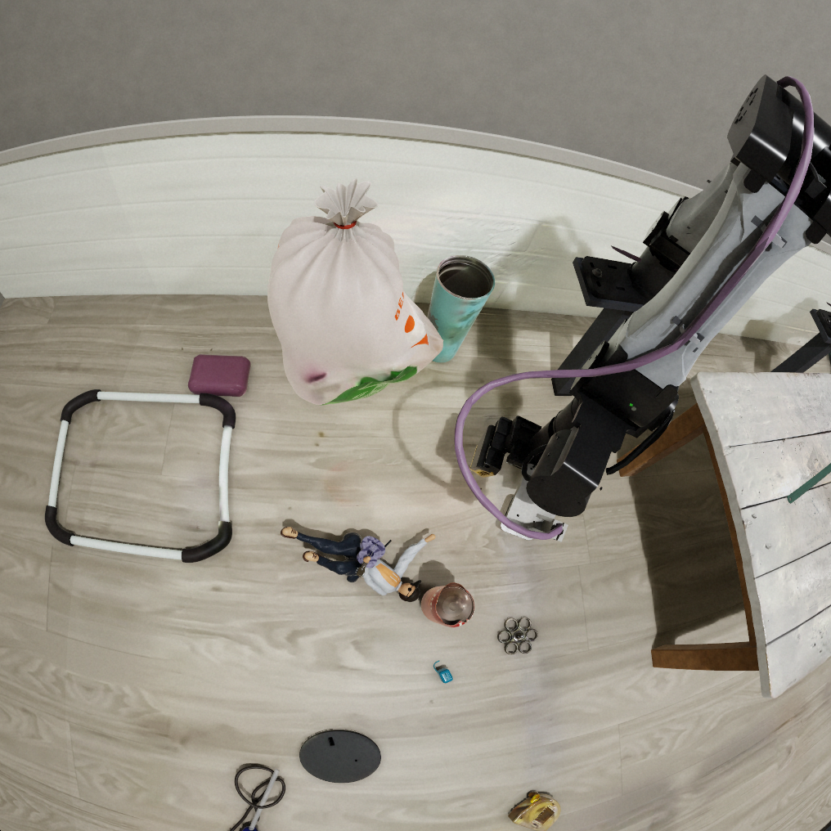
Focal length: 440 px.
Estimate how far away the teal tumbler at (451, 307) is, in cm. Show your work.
Real size ~ 8.0 cm
Endpoints: (431, 296), (474, 321)
Size in the image = sqrt((474 - 431)**2 + (321 - 296)**2) = 50 px
Distance from the camera = focal length * real size / size in the image = 440 * 8.0 / 50 = 70.4 cm
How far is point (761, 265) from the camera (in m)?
0.231
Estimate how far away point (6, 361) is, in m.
0.609
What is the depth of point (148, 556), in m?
0.541
